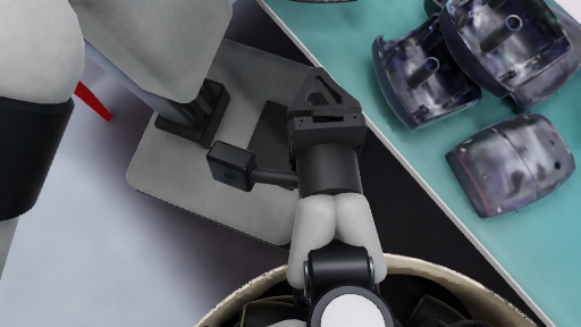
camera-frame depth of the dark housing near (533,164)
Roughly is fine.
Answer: ~0.47 metres
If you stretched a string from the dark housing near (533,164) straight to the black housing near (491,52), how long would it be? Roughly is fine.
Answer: ~0.14 metres
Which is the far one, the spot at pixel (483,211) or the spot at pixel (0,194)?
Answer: The spot at pixel (483,211)
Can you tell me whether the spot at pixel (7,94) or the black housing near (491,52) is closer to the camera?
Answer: The spot at pixel (7,94)
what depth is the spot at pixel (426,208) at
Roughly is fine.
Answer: ~1.20 metres
